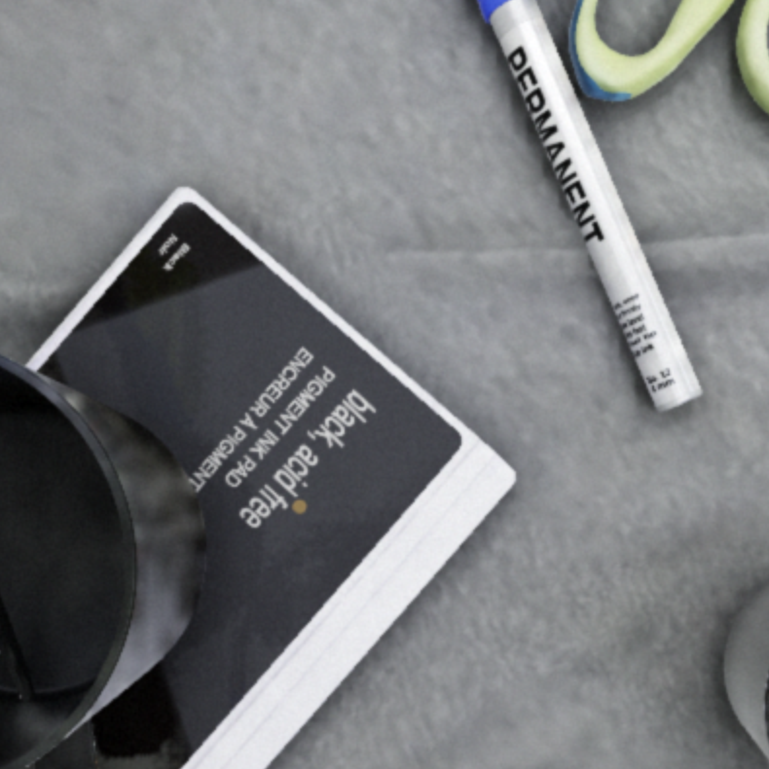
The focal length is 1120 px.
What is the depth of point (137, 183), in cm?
31.9
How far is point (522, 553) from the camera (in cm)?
32.2
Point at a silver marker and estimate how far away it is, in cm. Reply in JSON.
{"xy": [596, 205], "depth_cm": 30.5}
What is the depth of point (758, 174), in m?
0.317
